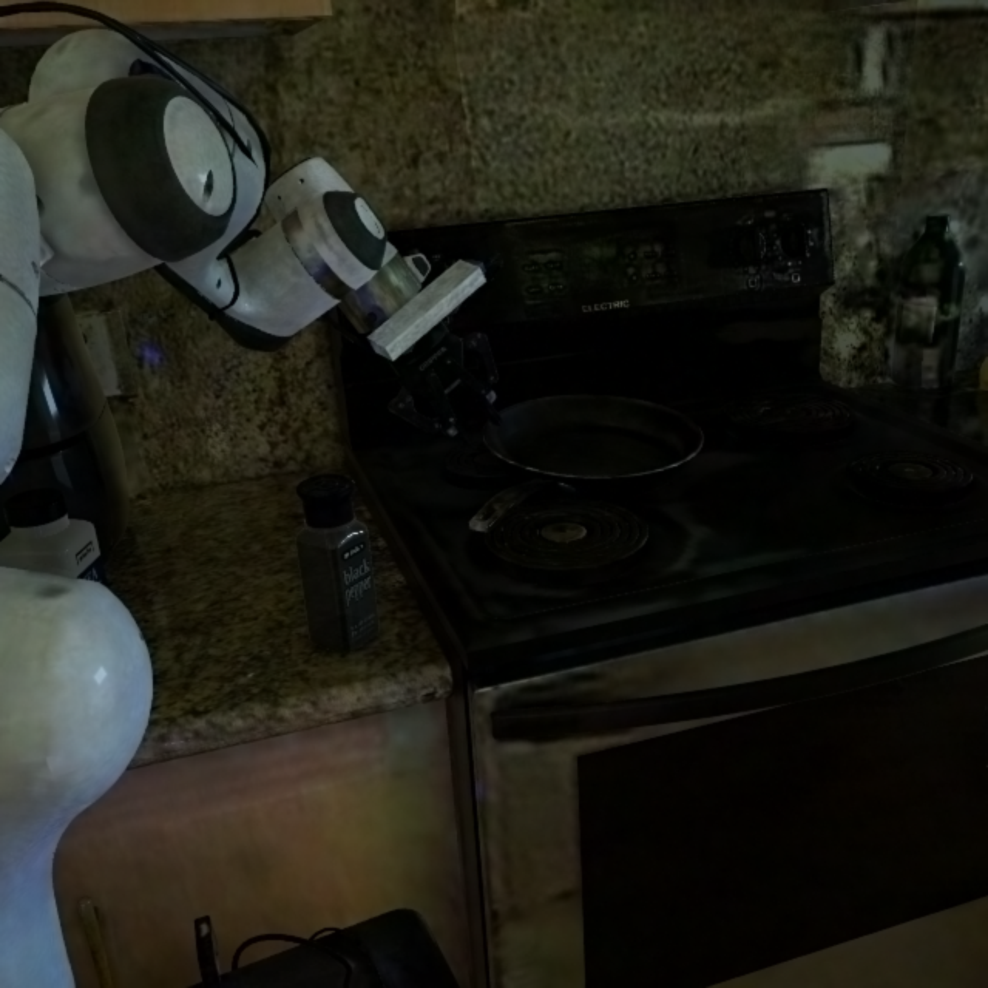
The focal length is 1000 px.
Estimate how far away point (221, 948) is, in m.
1.027
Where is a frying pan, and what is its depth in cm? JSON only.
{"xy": [534, 431], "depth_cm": 135.0}
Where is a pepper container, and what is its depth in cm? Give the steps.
Location: (338, 536)
Edge pixels: (324, 474), (346, 654)
Span in pixels = sqrt((346 - 324)^2 + (654 - 474)^2) = 181 px
True span ≈ 17.8 cm
Depth = focal length * true span / span in pixels = 1000 * 17.8 / 181 = 98.3 cm
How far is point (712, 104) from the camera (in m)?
1.475
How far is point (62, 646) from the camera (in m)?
0.387
